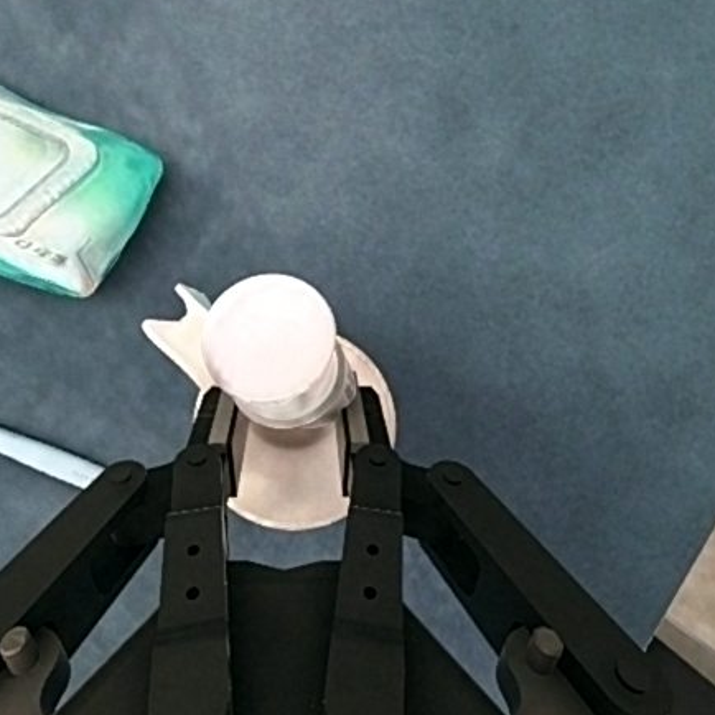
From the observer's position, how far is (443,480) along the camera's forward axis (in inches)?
4.89

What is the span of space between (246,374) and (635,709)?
0.089 m

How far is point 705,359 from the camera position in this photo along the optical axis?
1.066 feet

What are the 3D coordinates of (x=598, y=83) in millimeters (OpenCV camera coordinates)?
(148, -173, 304)

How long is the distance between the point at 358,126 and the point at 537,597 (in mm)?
264

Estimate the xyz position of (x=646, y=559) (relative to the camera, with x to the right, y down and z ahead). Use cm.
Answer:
(17.4, 12.2, 32.6)

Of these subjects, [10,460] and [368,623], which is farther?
[10,460]

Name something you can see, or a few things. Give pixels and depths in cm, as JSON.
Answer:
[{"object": "light blue toothbrush", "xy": [63, 470], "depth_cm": 26.0}, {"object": "white toothpaste tube", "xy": [331, 404], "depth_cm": 13.1}]

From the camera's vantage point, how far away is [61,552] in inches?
3.84

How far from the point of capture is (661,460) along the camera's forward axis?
0.324 meters

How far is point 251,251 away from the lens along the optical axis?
27.7 centimetres

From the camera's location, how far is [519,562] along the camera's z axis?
0.107 m

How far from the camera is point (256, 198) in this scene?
0.904ft

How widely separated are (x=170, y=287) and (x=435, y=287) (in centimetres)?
16.1

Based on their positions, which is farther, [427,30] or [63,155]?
[427,30]

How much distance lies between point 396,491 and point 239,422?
53mm

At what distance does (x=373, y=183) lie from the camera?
28.6 centimetres

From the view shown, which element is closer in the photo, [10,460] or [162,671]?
[162,671]
